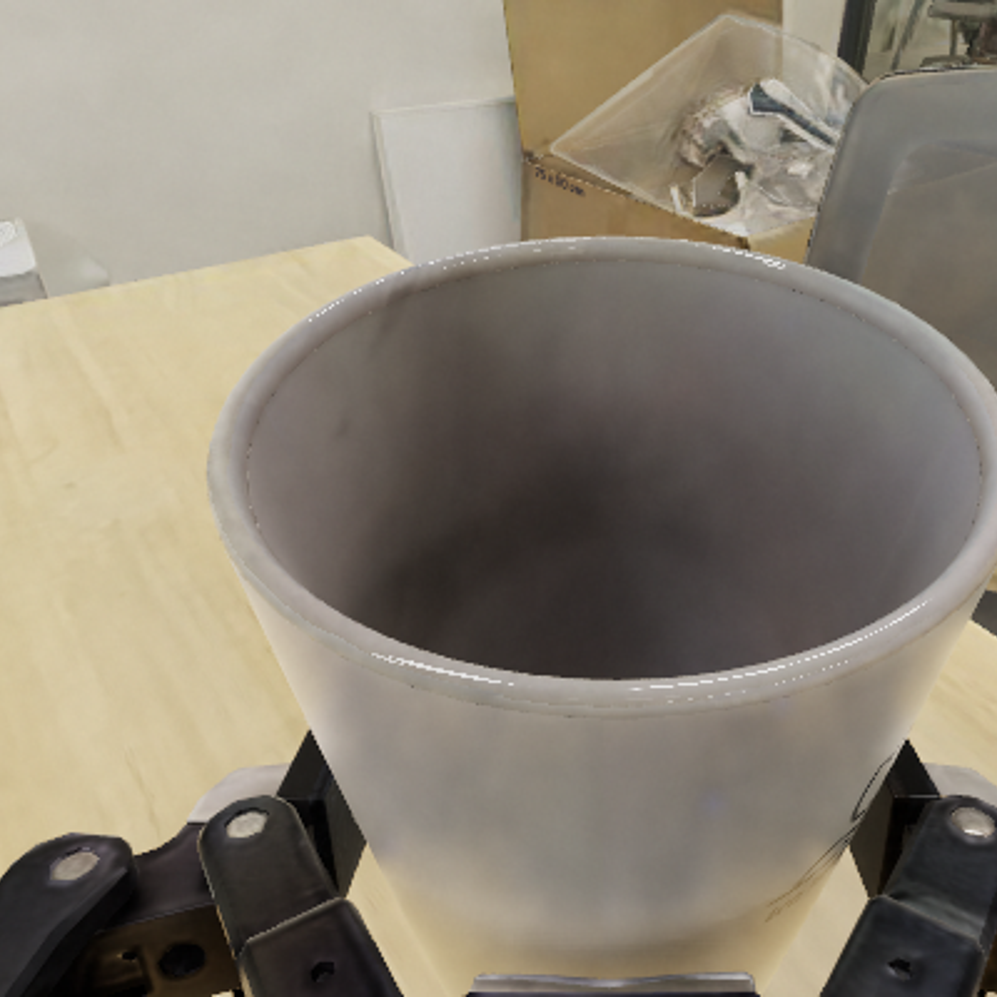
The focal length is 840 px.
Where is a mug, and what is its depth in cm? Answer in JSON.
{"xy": [724, 464], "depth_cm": 13.6}
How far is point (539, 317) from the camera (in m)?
0.126
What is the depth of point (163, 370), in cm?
47.7
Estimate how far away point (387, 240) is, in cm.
168.7
